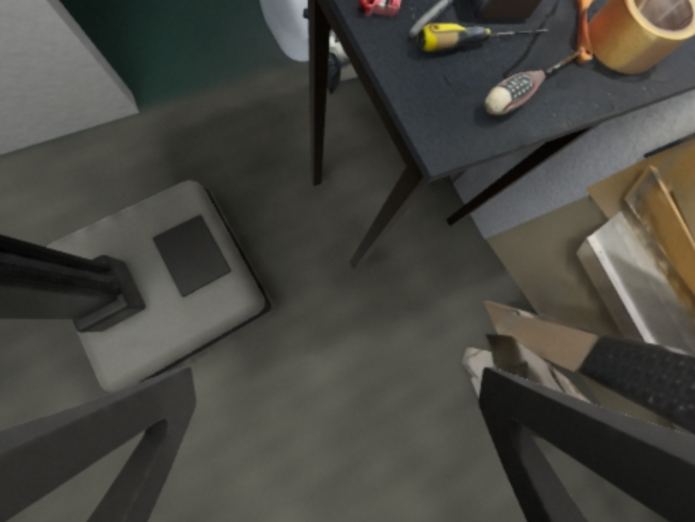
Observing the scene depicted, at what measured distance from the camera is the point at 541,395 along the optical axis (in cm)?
6.6

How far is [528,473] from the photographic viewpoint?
7.1 centimetres

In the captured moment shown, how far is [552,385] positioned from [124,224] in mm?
1344

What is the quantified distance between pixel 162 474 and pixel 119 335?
0.896 metres

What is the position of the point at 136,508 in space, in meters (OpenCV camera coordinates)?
(-0.048, 0.056, 0.064)

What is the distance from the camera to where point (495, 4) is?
0.372 metres

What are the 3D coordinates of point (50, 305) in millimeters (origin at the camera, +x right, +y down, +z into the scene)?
(-591, 86, 548)

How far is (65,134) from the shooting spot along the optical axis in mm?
1027

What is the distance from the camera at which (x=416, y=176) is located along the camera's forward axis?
40.1cm

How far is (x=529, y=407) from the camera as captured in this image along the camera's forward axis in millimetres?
70

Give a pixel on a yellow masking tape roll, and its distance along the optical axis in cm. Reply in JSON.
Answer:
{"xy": [640, 21], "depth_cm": 35.4}

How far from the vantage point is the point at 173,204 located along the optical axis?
840 mm

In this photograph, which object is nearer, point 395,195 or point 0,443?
point 0,443

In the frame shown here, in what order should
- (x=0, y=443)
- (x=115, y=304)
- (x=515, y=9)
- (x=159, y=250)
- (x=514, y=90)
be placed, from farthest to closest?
(x=159, y=250) > (x=115, y=304) > (x=515, y=9) > (x=514, y=90) > (x=0, y=443)

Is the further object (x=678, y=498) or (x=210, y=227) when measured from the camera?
(x=210, y=227)

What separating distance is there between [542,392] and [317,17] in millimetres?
628

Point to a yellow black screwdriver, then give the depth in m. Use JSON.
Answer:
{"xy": [473, 36], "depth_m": 0.364}

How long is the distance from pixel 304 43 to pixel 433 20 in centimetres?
104.5

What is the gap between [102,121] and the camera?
1.047m
